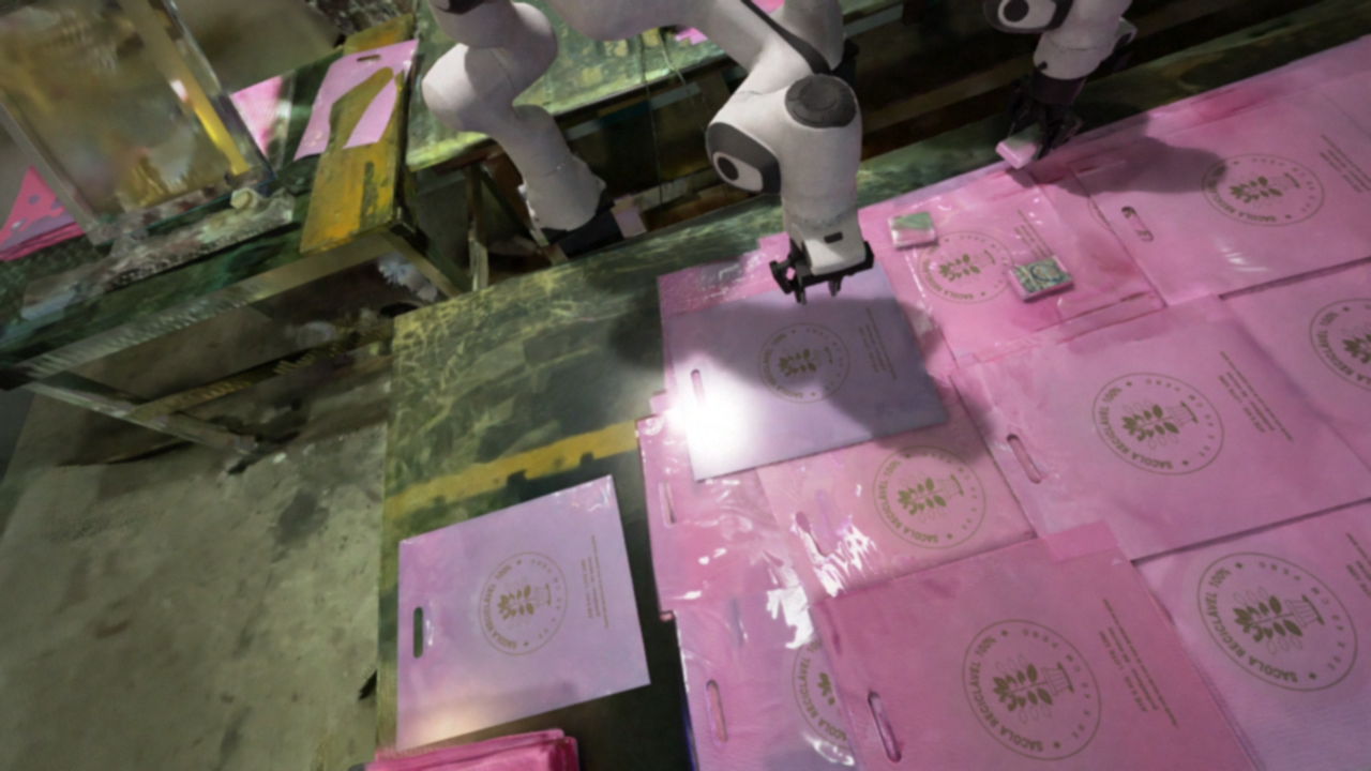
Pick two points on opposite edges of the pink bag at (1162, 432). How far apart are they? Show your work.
Actual size: about 40.9 cm
Endpoints: (1006, 479), (1299, 392)
Size in pixels = sqrt((1299 - 1006)^2 + (479 - 392)^2) = 306 px
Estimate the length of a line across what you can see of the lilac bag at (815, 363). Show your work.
Actual size: about 41.0 cm
Endpoints: (679, 396), (914, 340)
Size in pixels = sqrt((914 - 679)^2 + (396 - 340)^2) = 242 px
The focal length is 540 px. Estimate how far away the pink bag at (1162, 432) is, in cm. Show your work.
Distance from the camera = focal length * actual size / size in pixels = 540 * 40.9 / 306 = 72.2 cm
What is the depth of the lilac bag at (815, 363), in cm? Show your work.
Distance from the camera = focal length * actual size / size in pixels = 540 * 41.0 / 242 = 91.5 cm
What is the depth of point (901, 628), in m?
0.732
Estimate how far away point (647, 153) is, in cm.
241.7
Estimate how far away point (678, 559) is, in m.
0.848
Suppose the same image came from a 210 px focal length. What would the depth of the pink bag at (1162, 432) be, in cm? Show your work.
Distance from the camera = focal length * actual size / size in pixels = 210 * 40.9 / 306 = 28.1 cm
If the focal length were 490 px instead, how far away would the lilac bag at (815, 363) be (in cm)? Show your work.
Distance from the camera = focal length * actual size / size in pixels = 490 * 41.0 / 242 = 83.0 cm
